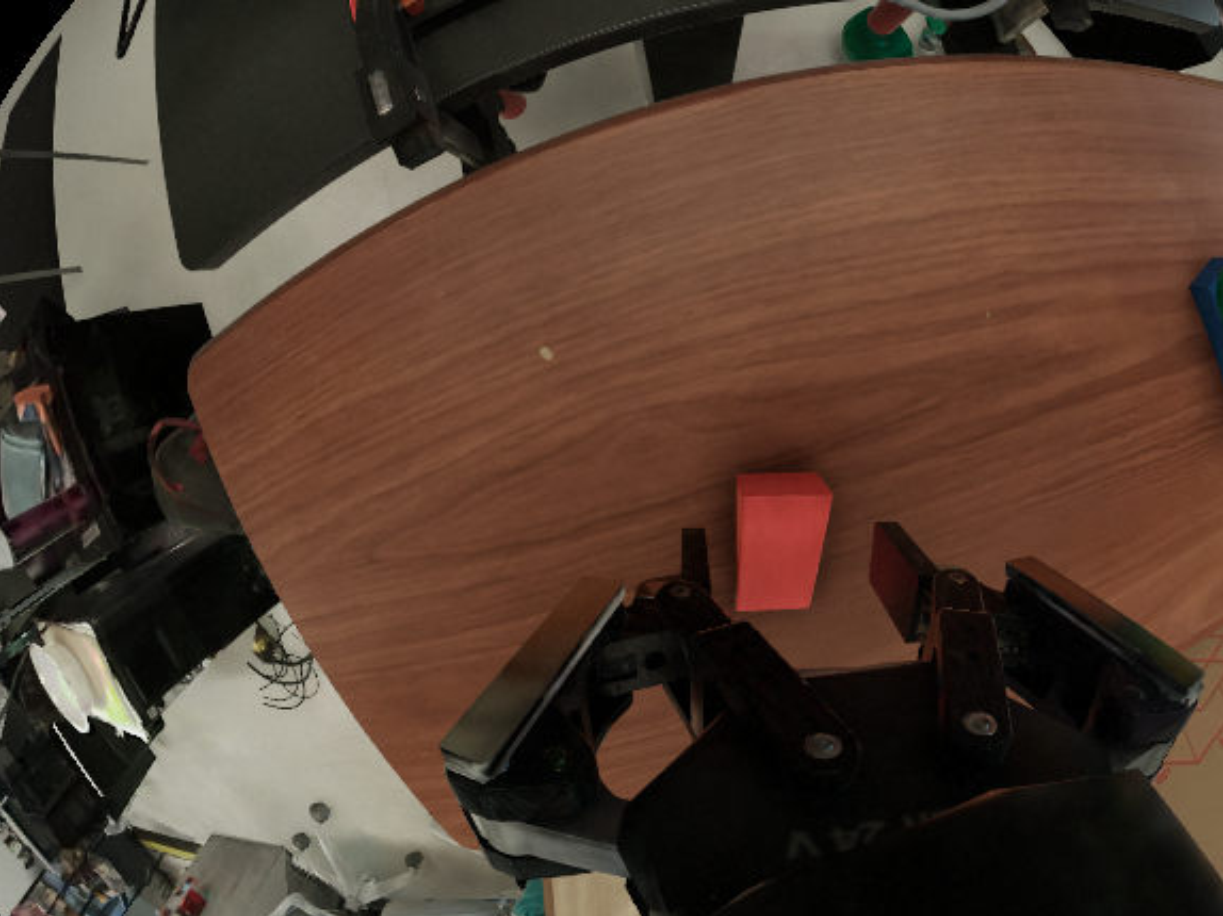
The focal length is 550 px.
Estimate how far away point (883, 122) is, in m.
0.153
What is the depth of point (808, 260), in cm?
17.4
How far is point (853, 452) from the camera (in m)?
0.199
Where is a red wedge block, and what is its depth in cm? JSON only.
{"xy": [774, 501], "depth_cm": 17.9}
